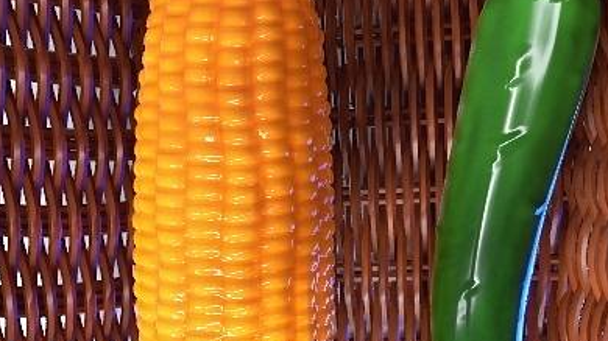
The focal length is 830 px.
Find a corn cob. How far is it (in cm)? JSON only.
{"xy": [248, 254], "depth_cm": 19.5}
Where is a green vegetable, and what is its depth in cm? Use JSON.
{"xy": [519, 116], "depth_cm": 19.2}
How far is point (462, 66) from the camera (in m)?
0.223
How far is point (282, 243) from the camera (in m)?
0.198
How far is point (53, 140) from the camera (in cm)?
22.1
